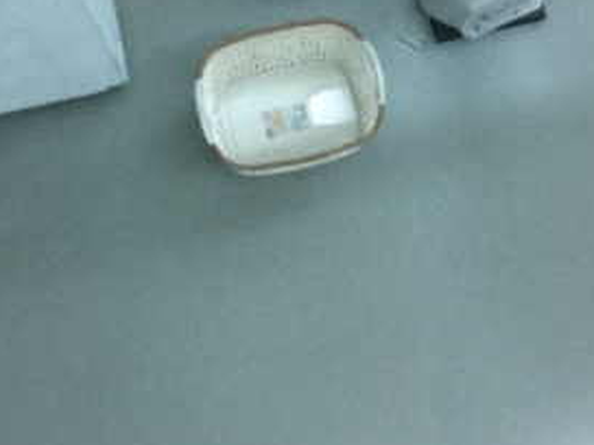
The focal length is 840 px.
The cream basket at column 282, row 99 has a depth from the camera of 1.50 meters.
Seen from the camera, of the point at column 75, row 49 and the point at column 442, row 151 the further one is the point at column 442, row 151.
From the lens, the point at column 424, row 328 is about 1.44 meters away.
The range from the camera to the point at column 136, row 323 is 1.44 meters.
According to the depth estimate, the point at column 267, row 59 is 1.48 meters from the camera.
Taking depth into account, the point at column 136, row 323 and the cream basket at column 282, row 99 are 0.47 meters apart.
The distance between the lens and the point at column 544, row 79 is 1.52 meters.
